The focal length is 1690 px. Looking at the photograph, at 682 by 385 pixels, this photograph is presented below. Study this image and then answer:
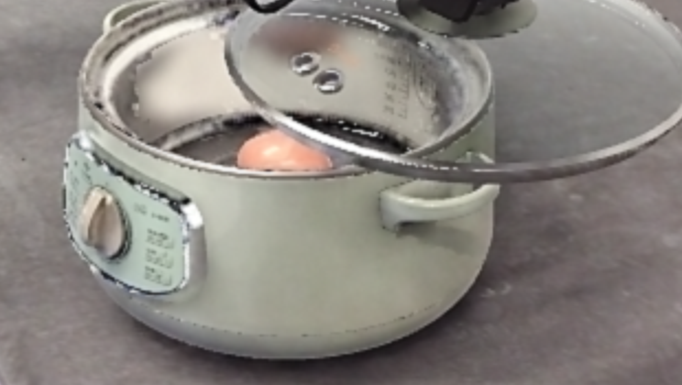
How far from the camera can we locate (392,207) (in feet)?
2.91

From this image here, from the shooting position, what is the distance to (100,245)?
91.7 centimetres

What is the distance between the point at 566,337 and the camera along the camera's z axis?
3.234ft

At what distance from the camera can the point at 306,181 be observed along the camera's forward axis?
2.864ft

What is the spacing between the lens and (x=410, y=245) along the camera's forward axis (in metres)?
0.92

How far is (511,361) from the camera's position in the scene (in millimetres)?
964

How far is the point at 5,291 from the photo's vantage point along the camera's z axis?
3.313 feet

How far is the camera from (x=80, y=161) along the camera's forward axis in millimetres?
932

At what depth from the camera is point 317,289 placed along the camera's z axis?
35.59 inches
